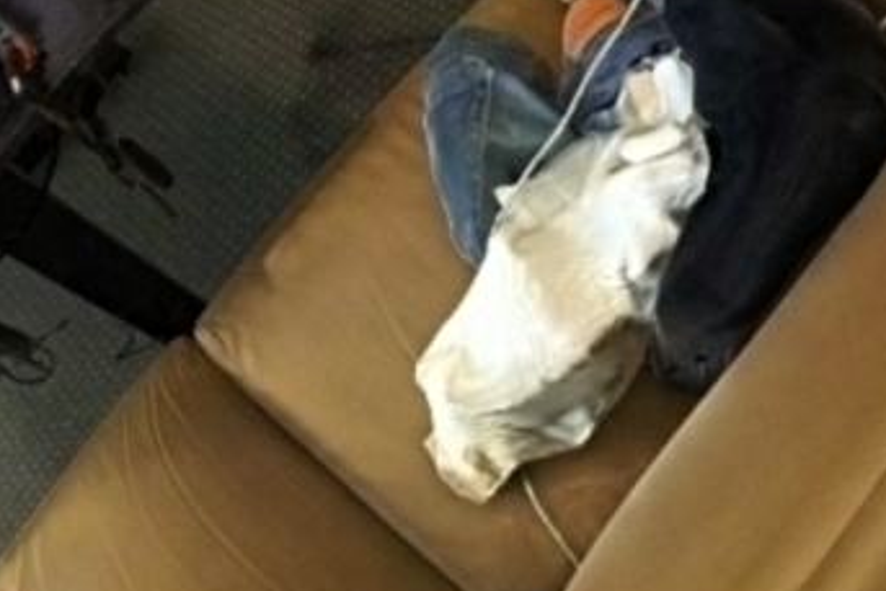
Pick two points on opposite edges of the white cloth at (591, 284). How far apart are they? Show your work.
Real size ~ 14.8 cm
Opposite edges: (499, 231), (650, 318)
Size in pixels = sqrt((650 - 499)**2 + (318 - 231)**2) = 174 px
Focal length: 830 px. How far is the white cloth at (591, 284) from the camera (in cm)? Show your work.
Depth = focal length * real size / size in pixels = 830 * 14.8 / 174 = 70.6 cm
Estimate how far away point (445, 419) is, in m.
0.719
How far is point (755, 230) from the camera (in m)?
0.523
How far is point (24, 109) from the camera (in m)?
0.685
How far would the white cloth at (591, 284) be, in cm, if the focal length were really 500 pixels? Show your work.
Depth = focal length * real size / size in pixels = 500 * 14.8 / 174 = 42.5 cm
